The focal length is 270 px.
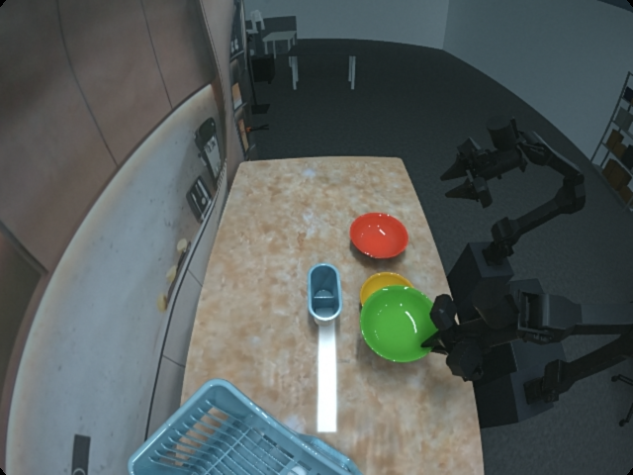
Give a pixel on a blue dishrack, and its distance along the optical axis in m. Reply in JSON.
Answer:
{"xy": [250, 440], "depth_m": 0.415}

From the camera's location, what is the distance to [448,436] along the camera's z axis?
43.8 cm

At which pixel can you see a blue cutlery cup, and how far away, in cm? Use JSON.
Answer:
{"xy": [324, 273], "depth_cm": 66.2}

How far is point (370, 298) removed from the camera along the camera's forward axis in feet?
1.79

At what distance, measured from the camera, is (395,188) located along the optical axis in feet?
3.19

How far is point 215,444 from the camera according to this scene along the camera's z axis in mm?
399

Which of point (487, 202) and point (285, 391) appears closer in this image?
point (487, 202)

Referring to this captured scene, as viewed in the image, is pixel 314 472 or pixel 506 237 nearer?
pixel 314 472

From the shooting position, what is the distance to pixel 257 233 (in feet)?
2.77

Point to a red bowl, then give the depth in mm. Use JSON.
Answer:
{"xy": [385, 229], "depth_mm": 815}

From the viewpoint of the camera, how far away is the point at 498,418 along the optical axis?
507 mm

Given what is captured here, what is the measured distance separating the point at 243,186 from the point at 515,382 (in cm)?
110.5

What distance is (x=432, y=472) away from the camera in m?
0.39

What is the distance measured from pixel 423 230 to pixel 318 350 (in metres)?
0.51

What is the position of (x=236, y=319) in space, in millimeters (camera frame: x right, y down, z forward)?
(-205, 210, 653)

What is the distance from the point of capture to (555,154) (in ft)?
1.41

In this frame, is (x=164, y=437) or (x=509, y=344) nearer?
(x=164, y=437)

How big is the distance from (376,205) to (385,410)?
2.125 ft

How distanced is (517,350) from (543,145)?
63.8 centimetres

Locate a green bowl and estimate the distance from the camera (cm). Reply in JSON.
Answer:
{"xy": [399, 307], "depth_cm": 57.1}

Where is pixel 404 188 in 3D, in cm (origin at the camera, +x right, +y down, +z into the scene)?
(33.2, -18.6, 97.4)
